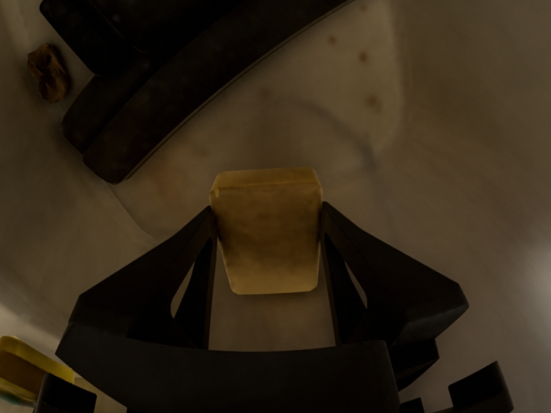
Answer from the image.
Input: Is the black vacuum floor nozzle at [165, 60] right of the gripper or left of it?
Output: left
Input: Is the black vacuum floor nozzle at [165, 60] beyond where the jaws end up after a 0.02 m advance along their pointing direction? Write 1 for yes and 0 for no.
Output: 1
